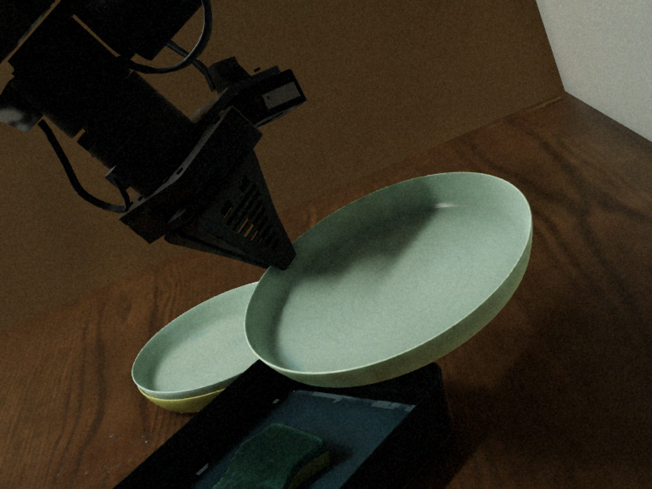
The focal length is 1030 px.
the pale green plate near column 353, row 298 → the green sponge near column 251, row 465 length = 15.6 cm
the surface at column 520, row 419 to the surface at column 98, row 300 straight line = 67.3 cm
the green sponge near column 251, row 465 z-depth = 70.5 cm
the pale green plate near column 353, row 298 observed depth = 63.0 cm
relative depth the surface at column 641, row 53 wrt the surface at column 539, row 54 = -29.4 cm
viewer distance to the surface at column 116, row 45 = 60.4 cm
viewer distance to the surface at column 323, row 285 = 65.9 cm
